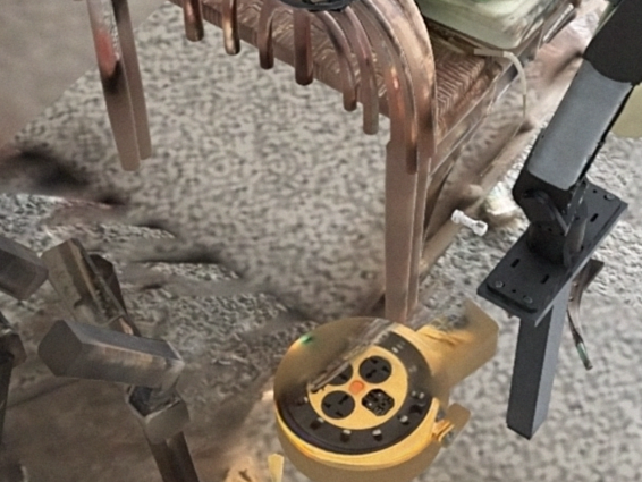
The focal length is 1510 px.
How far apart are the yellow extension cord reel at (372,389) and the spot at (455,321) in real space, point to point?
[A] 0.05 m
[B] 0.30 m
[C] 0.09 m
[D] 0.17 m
[D]
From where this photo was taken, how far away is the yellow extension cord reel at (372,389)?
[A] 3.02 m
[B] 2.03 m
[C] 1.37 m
[B]
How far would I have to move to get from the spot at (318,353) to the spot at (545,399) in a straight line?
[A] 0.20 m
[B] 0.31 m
[B]
